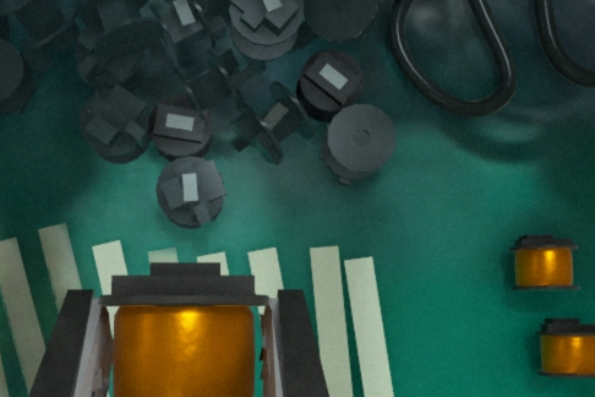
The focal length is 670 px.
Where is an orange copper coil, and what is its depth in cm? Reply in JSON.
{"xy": [194, 384], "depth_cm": 10.0}
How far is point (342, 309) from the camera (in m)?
0.314
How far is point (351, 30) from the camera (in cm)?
27.8
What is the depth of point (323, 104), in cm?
30.5
